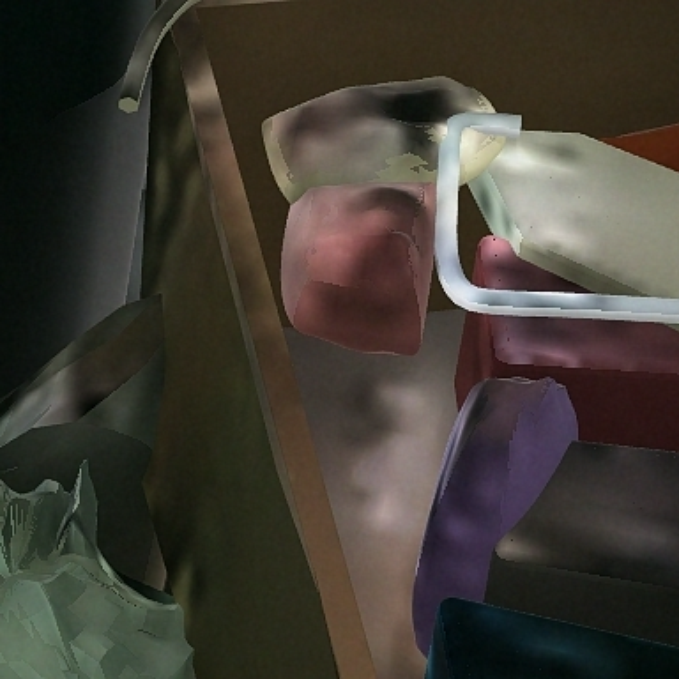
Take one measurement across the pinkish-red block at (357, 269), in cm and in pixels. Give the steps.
True size ~ 3.4 cm
Edges: (355, 349), (360, 184)
Apparent size = sqrt((360 - 355)**2 + (349 - 184)**2) = 165 px
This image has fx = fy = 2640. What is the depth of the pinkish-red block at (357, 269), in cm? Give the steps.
Depth = focal length * true size / apparent size = 2640 * 3.4 / 165 = 54.4 cm
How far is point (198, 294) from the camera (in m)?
0.514
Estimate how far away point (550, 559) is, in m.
0.506
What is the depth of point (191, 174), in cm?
52.1
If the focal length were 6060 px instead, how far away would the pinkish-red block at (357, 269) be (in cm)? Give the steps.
Depth = focal length * true size / apparent size = 6060 * 3.4 / 165 = 124.9 cm
